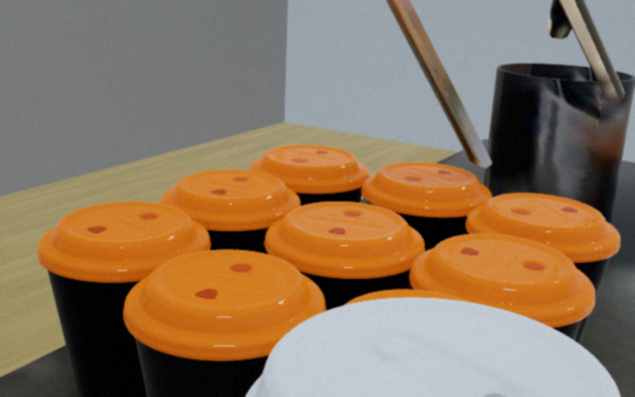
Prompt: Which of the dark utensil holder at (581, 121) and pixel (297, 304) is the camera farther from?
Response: the dark utensil holder at (581, 121)

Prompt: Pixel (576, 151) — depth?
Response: 633 mm

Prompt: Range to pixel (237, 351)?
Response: 284 mm

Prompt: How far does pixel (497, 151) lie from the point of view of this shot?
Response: 677 mm

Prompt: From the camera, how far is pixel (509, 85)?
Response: 653 mm

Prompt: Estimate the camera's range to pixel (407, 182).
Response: 483 mm

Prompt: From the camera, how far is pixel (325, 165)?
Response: 516 mm

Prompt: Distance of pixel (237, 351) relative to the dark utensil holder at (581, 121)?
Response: 447 mm

